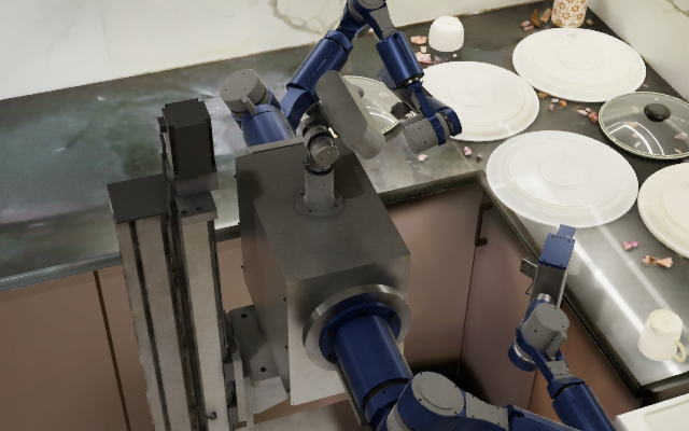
What's the as-the-crow-flies distance from the small round white cup at pixel x=449, y=33 to the white plate at pixel x=557, y=185?
1: 55 centimeters 2: 31 centimeters
Answer: 1
Give the 3D distance separating point x=363, y=136 and the glass lid at pixel x=652, y=116.
1: 107 centimeters 2: 66 centimeters 3: 41 centimeters
Answer: 1
what is distance of the white plate at pixel x=557, y=185 to the camera
1: 324 centimeters 2: 125 centimeters 3: 201 centimeters 4: 521 centimeters
Answer: 3
